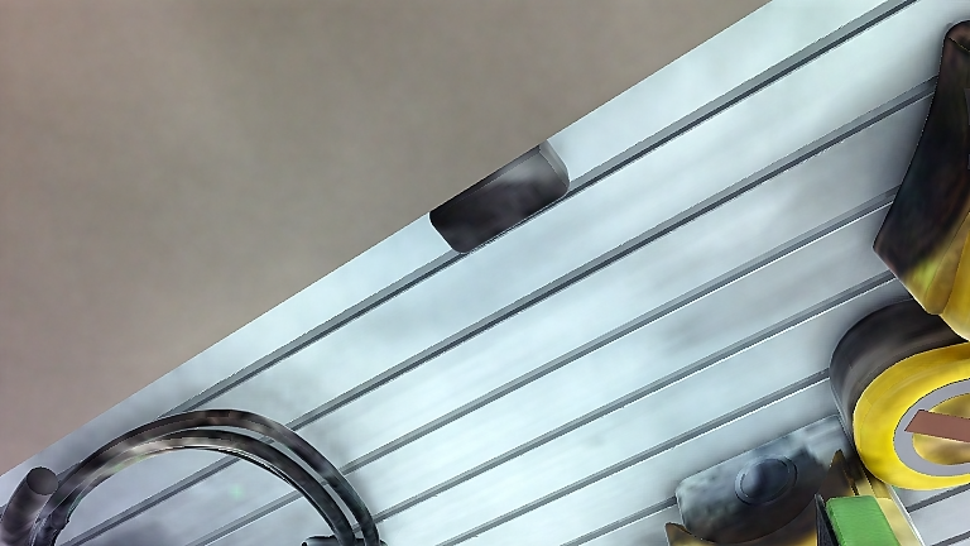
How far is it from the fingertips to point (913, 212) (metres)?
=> ~0.187 metres
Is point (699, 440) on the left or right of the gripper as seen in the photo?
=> right
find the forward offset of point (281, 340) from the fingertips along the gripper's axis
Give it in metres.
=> ~0.168 metres
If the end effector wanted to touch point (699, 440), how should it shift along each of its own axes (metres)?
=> right: 0.056 metres; down: 0.098 metres; forward: 0.192 metres
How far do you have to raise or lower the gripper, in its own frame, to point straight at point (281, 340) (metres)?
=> down: 0.048 metres
